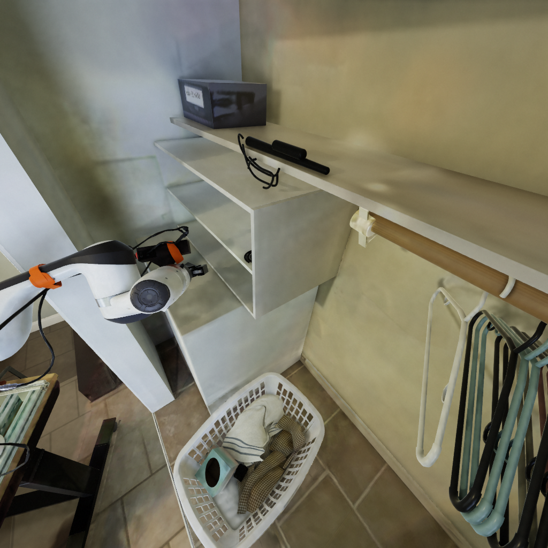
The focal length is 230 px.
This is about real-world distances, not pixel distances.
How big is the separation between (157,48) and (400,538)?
6.818ft

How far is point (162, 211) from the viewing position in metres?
1.071

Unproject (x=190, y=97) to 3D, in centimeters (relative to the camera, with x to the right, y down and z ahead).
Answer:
(-29.1, -61.9, 78.8)

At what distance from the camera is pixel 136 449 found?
141.9 centimetres

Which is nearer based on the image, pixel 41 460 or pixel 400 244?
pixel 400 244

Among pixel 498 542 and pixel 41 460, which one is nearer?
pixel 498 542

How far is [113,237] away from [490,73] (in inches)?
50.23

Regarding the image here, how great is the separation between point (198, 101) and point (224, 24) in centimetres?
36.0

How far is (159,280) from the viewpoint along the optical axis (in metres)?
0.459

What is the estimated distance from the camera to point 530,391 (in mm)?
294

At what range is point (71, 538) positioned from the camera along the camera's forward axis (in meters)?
1.071

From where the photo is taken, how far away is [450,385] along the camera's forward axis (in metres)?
0.321

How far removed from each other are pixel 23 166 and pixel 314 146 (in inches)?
26.21

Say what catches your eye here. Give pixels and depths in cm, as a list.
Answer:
- brown checkered towel [261,478]: 100.6 cm
- white laundry basket [226,507]: 97.6 cm
- clothes hanger [489,440]: 28.2 cm
- white towel [248,448]: 106.1 cm

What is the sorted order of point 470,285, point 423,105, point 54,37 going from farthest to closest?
point 54,37
point 470,285
point 423,105

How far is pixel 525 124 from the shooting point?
0.397 metres

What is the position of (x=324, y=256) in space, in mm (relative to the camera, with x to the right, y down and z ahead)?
(174, -62, 775)

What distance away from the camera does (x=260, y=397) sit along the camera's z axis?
3.906 ft
